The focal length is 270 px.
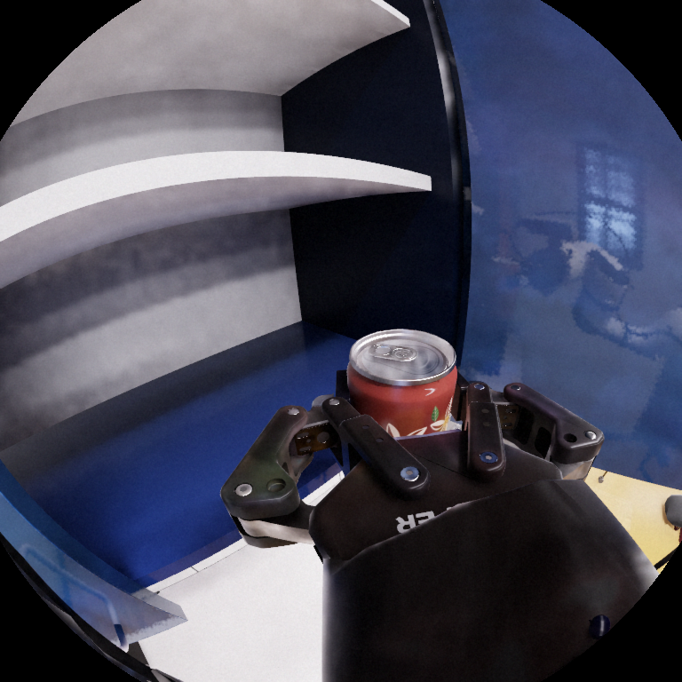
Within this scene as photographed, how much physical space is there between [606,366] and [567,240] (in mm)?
144

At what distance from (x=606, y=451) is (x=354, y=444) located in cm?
37.5

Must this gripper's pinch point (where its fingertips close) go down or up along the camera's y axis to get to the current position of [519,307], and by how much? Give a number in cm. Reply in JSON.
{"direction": "up", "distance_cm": 6.0}

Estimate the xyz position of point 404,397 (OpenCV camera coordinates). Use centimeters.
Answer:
(2.7, 2.4, 11.2)

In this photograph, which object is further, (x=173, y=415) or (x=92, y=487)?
(x=173, y=415)

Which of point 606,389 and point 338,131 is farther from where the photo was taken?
point 338,131

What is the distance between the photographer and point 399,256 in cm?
34.6

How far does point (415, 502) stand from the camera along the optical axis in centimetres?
6.5

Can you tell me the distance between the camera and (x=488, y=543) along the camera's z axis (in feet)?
0.091

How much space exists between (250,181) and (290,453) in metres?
0.168

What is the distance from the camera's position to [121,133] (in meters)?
0.225

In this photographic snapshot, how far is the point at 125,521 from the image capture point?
0.153 meters

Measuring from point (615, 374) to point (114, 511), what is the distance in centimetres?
53.7

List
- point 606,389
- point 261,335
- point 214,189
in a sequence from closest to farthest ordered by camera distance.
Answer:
1. point 214,189
2. point 606,389
3. point 261,335

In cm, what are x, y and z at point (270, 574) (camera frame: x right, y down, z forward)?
(-20.7, 68.2, 57.2)

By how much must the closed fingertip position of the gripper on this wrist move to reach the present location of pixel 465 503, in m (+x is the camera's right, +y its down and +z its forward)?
(-0.011, 0.005, -0.132)

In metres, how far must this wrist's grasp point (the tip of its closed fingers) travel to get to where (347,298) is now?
0.296

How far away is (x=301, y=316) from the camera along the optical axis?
22.63 inches

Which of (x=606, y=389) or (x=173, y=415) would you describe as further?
(x=173, y=415)

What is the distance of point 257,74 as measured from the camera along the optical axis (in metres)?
0.276

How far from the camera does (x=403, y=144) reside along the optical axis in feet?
0.890

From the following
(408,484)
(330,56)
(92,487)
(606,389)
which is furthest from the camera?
(330,56)

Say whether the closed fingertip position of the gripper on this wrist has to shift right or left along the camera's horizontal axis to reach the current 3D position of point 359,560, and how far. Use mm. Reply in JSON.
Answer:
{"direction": "left", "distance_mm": 29}

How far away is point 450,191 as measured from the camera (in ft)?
0.848

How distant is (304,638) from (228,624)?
0.212 m

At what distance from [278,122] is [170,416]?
53.7cm

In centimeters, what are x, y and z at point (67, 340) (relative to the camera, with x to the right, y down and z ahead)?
(-41.3, -0.1, 26.2)
